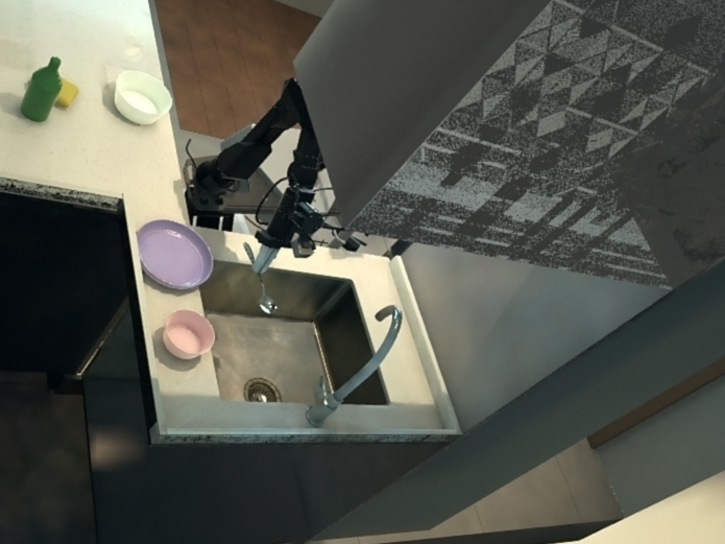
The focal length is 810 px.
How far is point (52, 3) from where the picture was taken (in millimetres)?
2256

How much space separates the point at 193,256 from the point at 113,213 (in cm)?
21.7

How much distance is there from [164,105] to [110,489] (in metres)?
1.107

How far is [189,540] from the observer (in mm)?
2382

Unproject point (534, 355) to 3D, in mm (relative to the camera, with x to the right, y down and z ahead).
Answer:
(417, 202, 1965)

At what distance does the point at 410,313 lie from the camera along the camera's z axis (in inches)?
91.67

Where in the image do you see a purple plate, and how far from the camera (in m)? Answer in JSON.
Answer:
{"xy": [178, 250], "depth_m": 1.990}

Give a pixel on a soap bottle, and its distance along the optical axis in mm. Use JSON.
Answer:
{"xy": [49, 91], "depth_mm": 1902}

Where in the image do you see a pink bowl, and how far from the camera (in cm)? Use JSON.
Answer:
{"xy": [190, 334], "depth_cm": 186.3}

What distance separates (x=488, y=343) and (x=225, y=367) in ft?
2.274

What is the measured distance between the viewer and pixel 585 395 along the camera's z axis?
221.5cm

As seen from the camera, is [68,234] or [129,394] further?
[129,394]

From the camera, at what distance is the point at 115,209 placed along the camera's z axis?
1956 mm

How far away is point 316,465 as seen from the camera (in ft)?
8.652

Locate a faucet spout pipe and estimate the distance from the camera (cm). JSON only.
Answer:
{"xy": [391, 338], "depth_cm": 176.8}

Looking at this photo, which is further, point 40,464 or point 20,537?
point 40,464

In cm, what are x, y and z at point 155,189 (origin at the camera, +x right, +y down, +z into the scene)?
(-52.9, -21.1, 207.1)

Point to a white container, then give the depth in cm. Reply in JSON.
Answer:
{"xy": [152, 96], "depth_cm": 224.4}

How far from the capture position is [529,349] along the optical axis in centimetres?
198.0

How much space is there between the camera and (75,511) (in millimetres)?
2367

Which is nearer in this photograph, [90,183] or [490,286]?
[90,183]

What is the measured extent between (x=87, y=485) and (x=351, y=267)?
1.039 m
